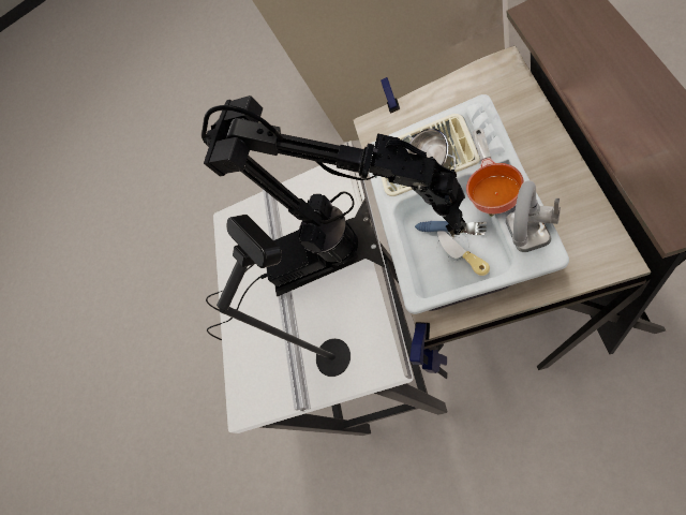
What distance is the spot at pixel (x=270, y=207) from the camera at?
About 40.6 inches
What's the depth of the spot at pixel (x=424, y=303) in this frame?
About 28.7 inches
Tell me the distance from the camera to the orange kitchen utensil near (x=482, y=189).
About 30.0 inches
